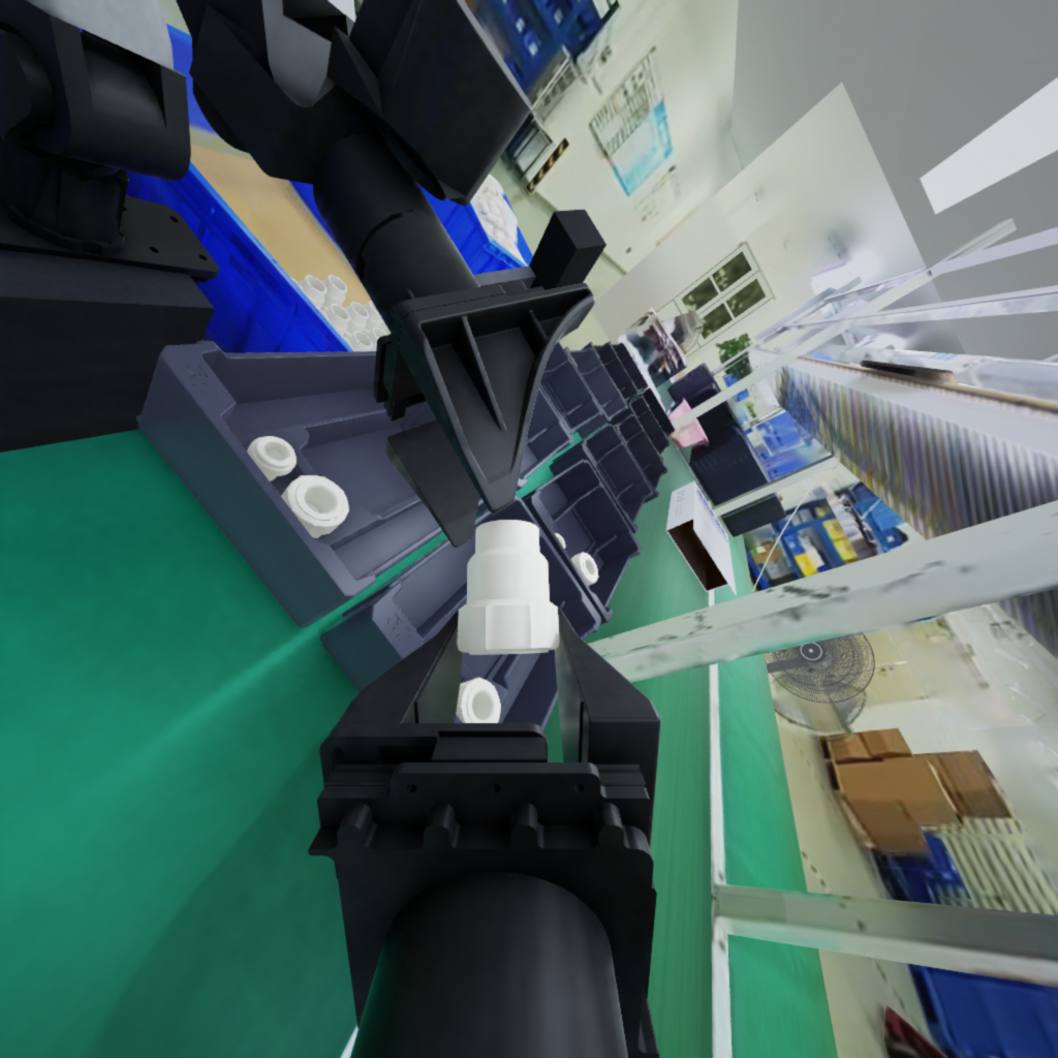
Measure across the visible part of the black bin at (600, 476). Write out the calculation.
True span ≈ 20.3 cm
Opposite edges: (578, 443), (637, 531)
Span in the image = √((637 − 578)² + (531 − 443)²) = 106 px
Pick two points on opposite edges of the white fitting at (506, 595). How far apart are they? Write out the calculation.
True span ≈ 5.6 cm
Opposite edges: (504, 519), (508, 653)
Span in the image = √((508 − 504)² + (653 − 519)²) = 134 px
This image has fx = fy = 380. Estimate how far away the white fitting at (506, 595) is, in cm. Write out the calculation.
Distance = focal length × true span ÷ span in the image = 380 × 5.6 ÷ 134 = 15.9 cm
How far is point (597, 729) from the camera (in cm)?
10.9
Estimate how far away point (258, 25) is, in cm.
17.0
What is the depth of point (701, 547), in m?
1.39
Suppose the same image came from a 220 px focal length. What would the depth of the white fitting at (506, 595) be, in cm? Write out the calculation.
Distance = focal length × true span ÷ span in the image = 220 × 5.6 ÷ 134 = 9.2 cm
